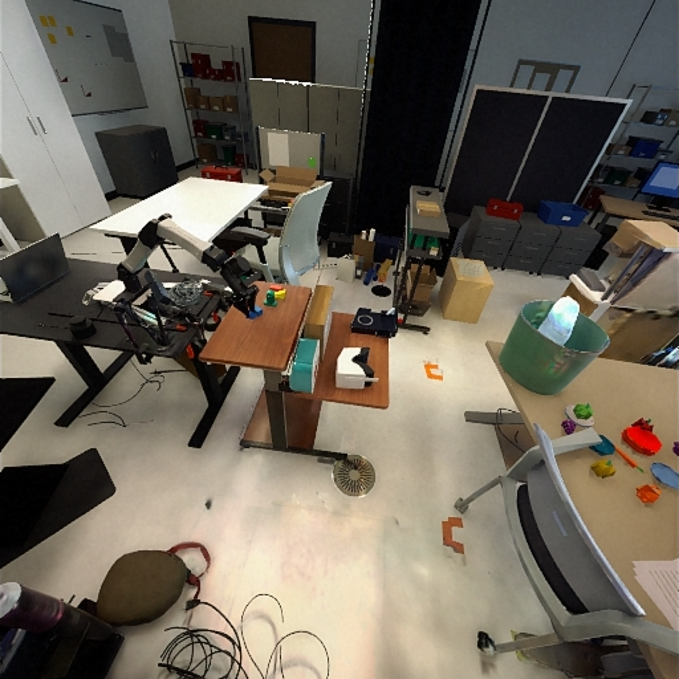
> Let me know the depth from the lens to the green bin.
About 1.28 metres.
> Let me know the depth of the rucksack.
About 1.17 metres.
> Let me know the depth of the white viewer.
About 1.28 metres.
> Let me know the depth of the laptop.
About 1.35 metres.
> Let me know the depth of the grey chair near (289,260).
About 2.02 metres.
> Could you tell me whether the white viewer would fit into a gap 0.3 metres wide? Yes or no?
Yes.
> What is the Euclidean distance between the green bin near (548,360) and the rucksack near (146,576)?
About 1.82 metres.
